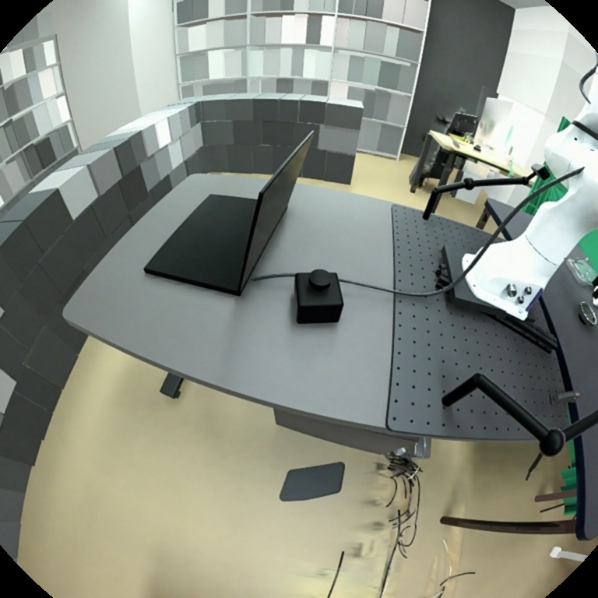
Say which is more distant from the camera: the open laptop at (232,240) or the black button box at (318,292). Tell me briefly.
The open laptop.

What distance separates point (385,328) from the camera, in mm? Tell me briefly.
Approximately 486 millimetres.

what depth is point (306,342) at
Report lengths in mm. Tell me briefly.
It's roughly 462 millimetres from the lens.

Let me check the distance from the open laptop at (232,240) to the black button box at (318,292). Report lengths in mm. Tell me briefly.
They're about 265 millimetres apart.

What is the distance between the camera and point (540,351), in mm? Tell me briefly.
That's 441 millimetres.

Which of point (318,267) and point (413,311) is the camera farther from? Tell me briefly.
Looks like point (318,267).

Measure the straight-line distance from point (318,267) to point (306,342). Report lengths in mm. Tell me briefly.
Estimated: 189 millimetres.

